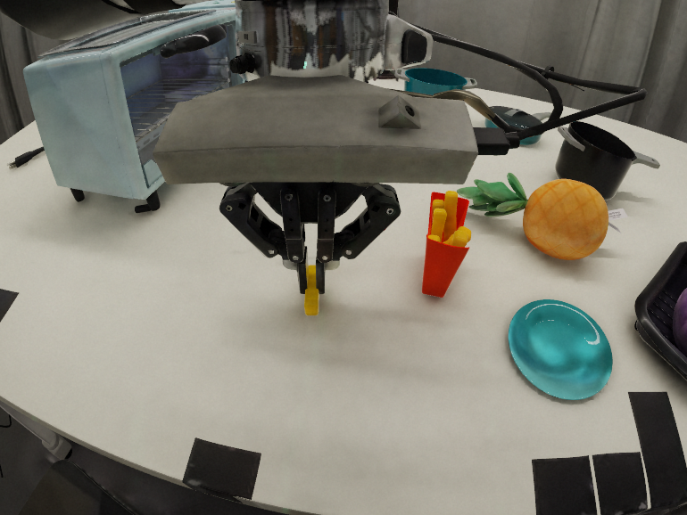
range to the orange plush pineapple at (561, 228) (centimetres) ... 34.5
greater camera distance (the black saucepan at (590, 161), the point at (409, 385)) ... black saucepan at (590, 161)
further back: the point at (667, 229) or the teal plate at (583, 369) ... point at (667, 229)
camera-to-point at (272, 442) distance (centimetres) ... 24.2
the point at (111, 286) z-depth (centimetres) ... 34.5
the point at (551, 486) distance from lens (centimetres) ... 20.7
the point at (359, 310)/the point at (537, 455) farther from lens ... point at (359, 310)
